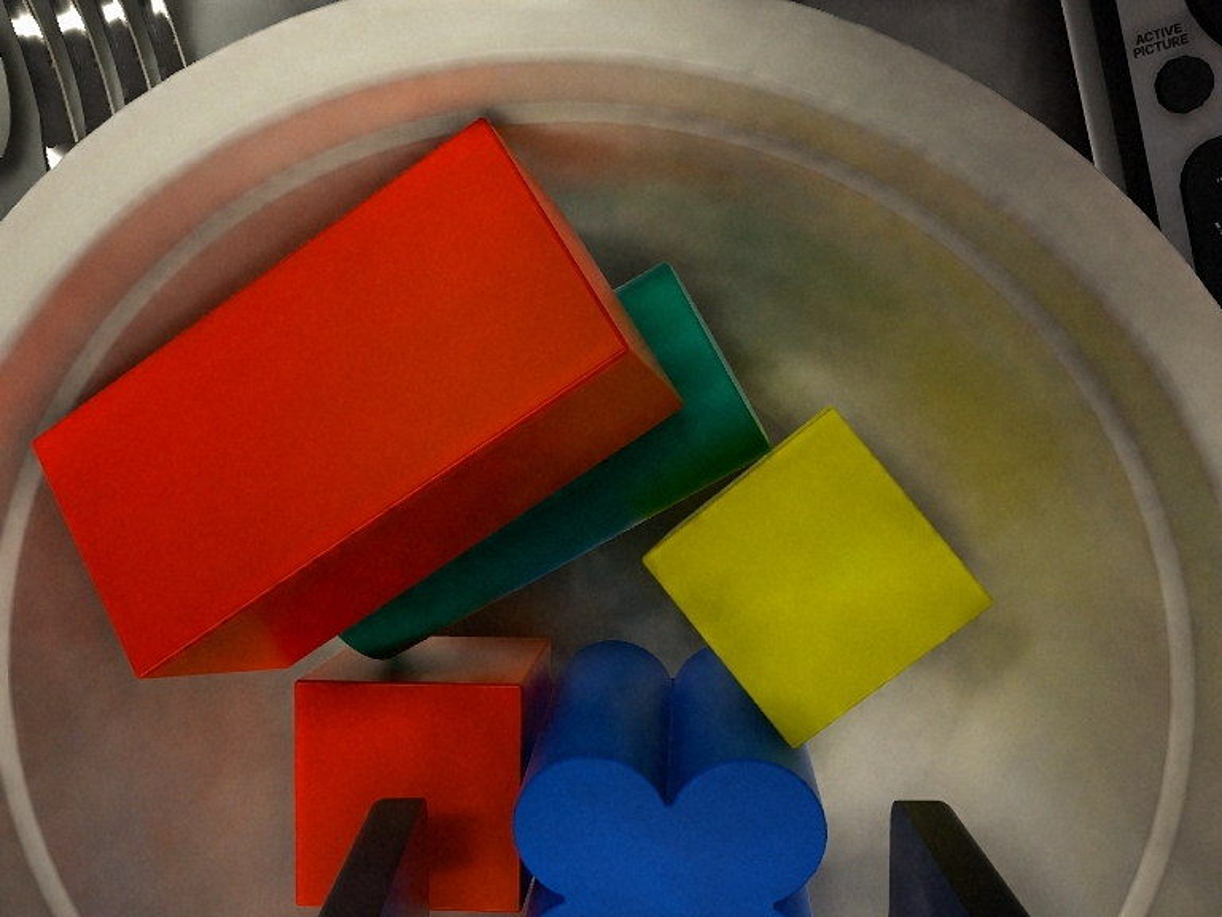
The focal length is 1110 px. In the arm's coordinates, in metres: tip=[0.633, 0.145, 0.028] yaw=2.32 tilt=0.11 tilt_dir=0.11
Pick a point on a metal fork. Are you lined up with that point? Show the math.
Metal fork: at (42, 69)
Spot straight below the gripper: (665, 740)
Offset right in the picture ≈ -0.091 m
Offset up in the picture ≈ 0.099 m
Picture right, in the arm's axes = (cos(yaw), sin(yaw)) = (cos(2.32), sin(2.32)) = (-0.681, 0.732)
Picture up, in the arm's axes = (-sin(yaw), cos(yaw)) = (-0.732, -0.681)
Move = offset right × picture right + offset up × picture up = -0.091 × (-0.681, 0.732) + 0.099 × (-0.732, -0.681) = (-0.010, -0.134) m
Target = tip + move = (0.633, 0.145) + (-0.010, -0.134) = (0.623, 0.011) m
Length of the move = √((-0.010)² + (-0.134)²) = 0.134 m
Lined up (within 0.02 m)? 0.134 ≥ 0.02, so no
